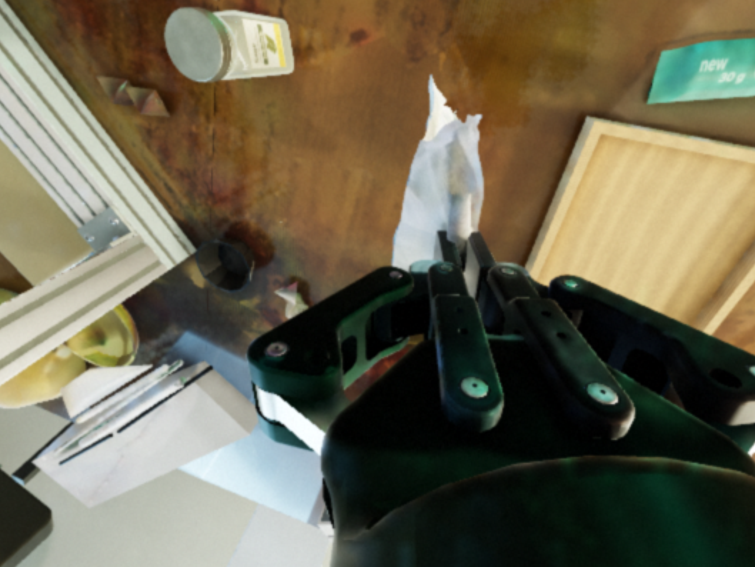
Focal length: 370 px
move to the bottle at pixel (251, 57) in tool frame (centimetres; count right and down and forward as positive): -13.7, -8.1, 15.2
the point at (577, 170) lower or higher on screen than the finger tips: higher
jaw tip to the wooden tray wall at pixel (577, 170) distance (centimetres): 19.5
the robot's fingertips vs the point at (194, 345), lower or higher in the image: higher
